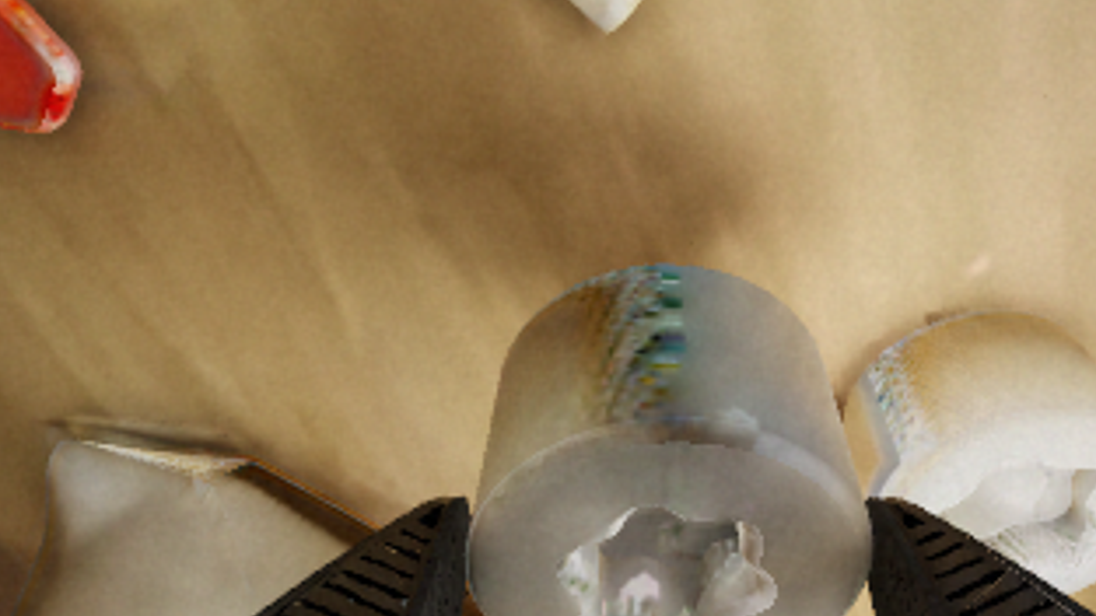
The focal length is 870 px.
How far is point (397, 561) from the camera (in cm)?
10.7
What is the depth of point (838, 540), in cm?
11.3
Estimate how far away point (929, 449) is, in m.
0.19
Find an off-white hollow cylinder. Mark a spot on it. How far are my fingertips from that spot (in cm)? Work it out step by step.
Where the fingertips would meet: at (665, 492), depth: about 12.9 cm
Off-white hollow cylinder: at (747, 505), depth: about 10.9 cm
Forward = object depth - fingertip depth = 10.9 - 12.9 = -2.0 cm
Right of the fingertips: about 0.9 cm
Down from the fingertips: about -0.2 cm
Distance = sqrt(forward^2 + right^2 + down^2) = sqrt((-2.0)^2 + 0.9^2 + (-0.2)^2) = 2.2 cm
